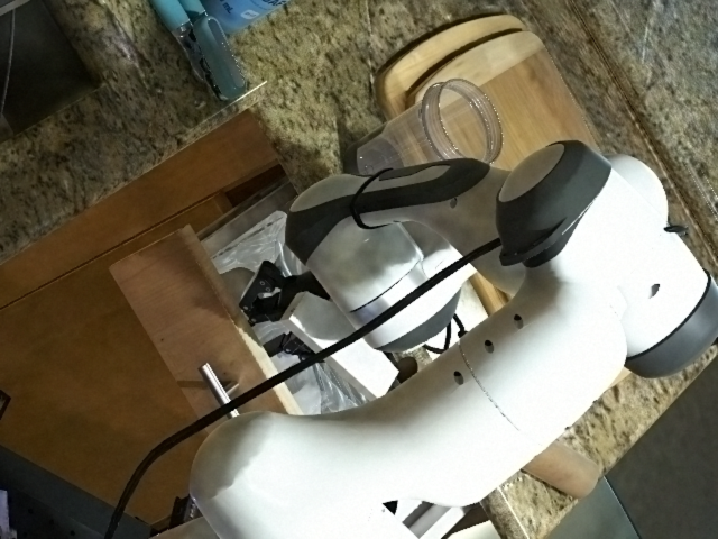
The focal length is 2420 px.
* **the teal can opener @ x=210, y=66 observed depth:** 2.45 meters.
* **the spot at pixel x=435, y=322 observed depth:** 2.30 meters.
* **the spot at pixel x=201, y=439 camera distance:** 2.84 meters.
